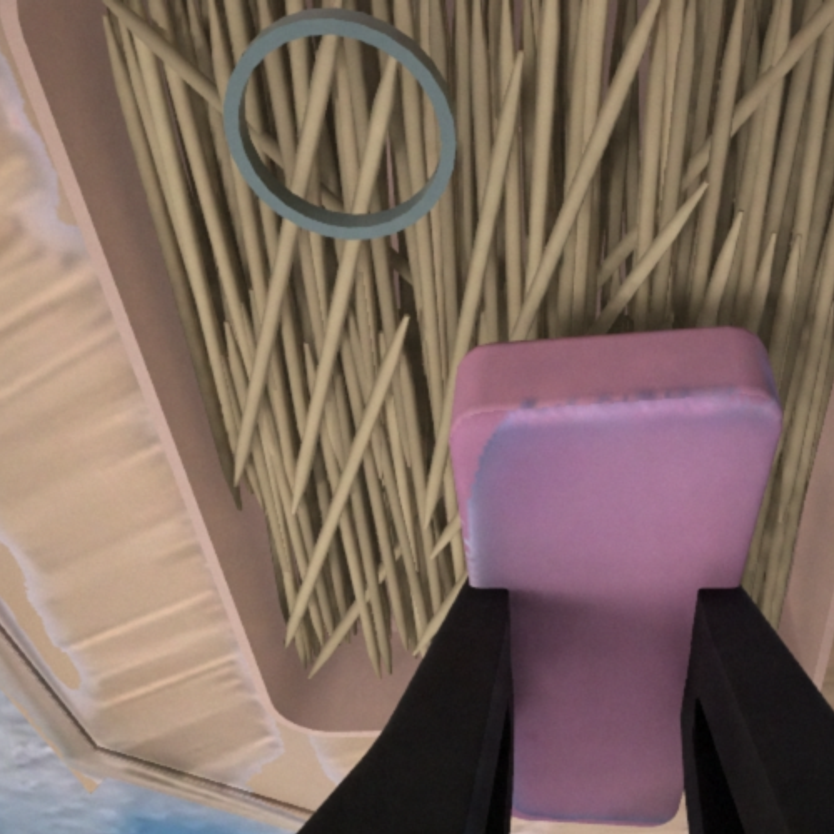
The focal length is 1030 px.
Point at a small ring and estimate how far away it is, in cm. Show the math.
Position in the image: (406, 54)
Opposite edges: (233, 69), (450, 178)
Apparent size = sqrt((450 - 233)**2 + (178 - 69)**2) = 243 px
Actual size ~ 2.0 cm
Distance = focal length * actual size / apparent size = 1030 * 2.0 / 243 = 8.5 cm
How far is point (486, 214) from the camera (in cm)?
10.0
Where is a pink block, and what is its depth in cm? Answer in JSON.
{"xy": [636, 481], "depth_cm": 8.8}
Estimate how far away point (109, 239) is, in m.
0.10
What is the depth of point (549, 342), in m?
0.09
